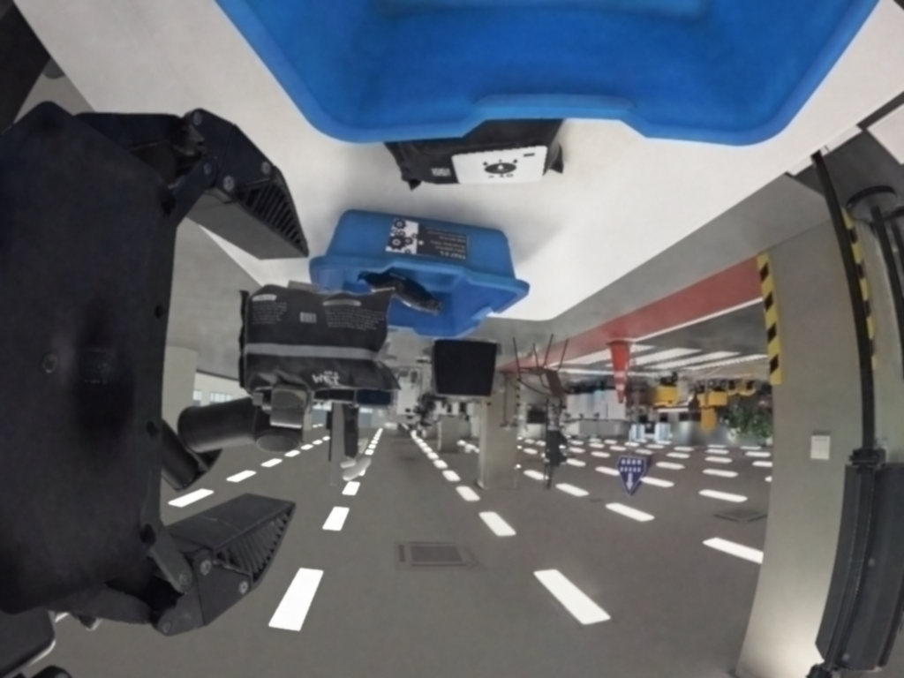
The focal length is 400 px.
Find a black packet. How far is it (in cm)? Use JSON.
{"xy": [425, 297], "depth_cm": 58.7}
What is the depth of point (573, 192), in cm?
36.0
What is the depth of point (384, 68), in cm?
17.2
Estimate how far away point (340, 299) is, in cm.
28.4
